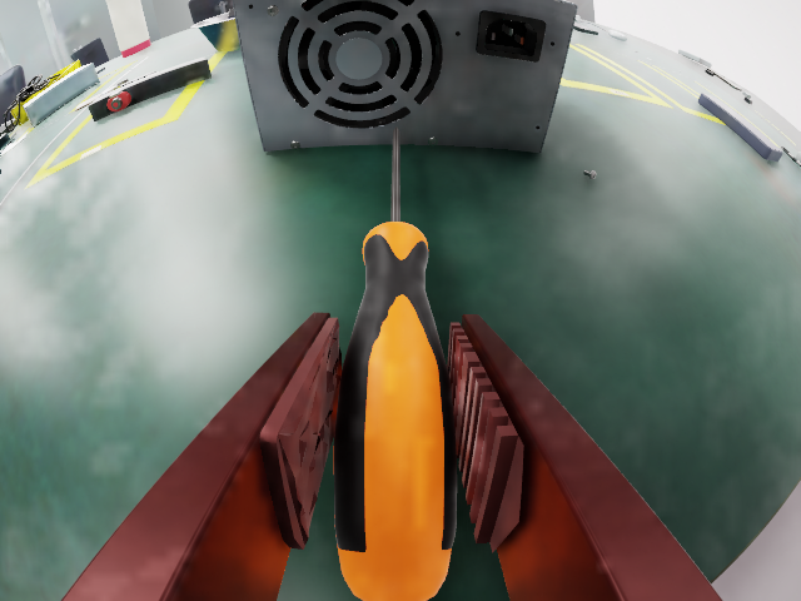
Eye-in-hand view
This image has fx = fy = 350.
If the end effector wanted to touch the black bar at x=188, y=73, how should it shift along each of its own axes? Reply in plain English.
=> In the end effector's own frame, reaching the black bar at x=188, y=73 takes a move of 0.212 m left, 0.191 m up and 0.235 m forward.
